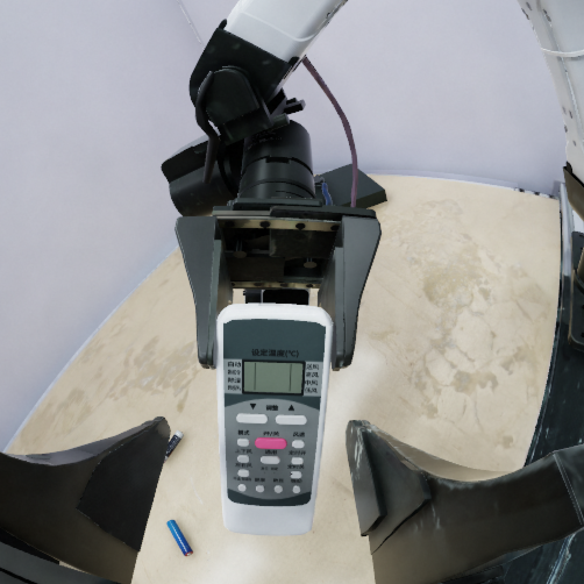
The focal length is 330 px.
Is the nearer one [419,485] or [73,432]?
[419,485]

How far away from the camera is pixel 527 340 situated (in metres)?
0.294

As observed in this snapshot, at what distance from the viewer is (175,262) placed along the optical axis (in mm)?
661

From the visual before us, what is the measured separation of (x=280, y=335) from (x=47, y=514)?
0.370ft

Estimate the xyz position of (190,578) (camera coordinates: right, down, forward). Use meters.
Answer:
(-0.094, 0.268, 0.218)

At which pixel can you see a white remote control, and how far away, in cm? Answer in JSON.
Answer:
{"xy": [292, 379], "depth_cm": 14.7}

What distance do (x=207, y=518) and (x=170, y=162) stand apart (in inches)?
13.16

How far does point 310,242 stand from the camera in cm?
20.7

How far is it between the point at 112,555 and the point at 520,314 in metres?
0.410

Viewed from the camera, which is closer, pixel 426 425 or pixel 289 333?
pixel 289 333

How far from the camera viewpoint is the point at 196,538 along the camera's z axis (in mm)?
251

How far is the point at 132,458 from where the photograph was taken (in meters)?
0.097

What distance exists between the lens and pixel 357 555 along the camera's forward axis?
0.206 meters

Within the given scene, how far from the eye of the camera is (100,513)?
0.231 feet

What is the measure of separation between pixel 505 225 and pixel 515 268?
0.099 metres

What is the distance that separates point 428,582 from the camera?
54mm

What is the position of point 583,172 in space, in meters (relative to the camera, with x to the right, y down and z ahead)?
(0.252, -0.115, 0.199)

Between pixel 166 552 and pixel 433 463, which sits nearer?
pixel 433 463
